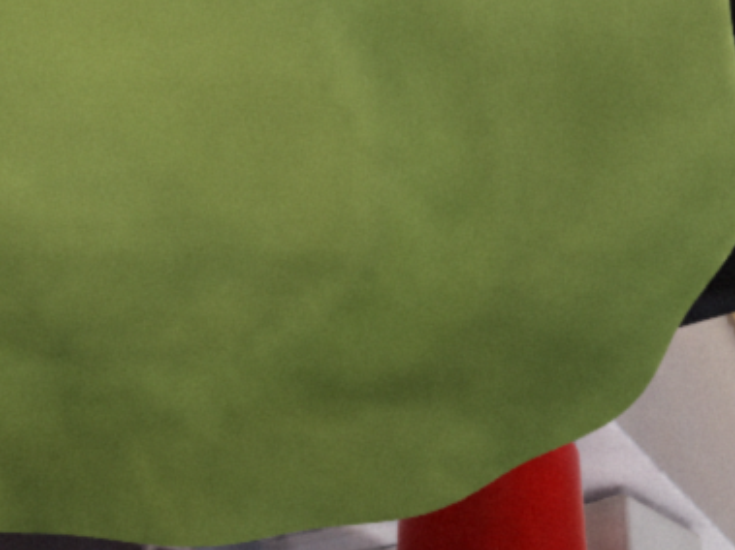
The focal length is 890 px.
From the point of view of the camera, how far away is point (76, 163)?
63 mm

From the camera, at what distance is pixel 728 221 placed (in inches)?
2.07

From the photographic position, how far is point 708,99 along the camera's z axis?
0.151 ft

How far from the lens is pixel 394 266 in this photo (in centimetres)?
6.7

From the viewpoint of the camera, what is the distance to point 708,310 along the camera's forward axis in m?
0.091

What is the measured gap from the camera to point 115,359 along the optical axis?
0.081m

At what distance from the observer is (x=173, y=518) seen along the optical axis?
0.094 m

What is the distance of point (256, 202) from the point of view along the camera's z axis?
64 mm

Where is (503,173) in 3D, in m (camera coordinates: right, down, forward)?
(0.009, -0.007, 0.056)

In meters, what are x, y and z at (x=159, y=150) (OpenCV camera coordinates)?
(-0.013, -0.008, 0.061)

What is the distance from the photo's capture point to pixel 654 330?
62mm

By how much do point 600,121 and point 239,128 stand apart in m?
0.023

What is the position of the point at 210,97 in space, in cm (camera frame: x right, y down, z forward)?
(-1.0, -1.1, 5.7)
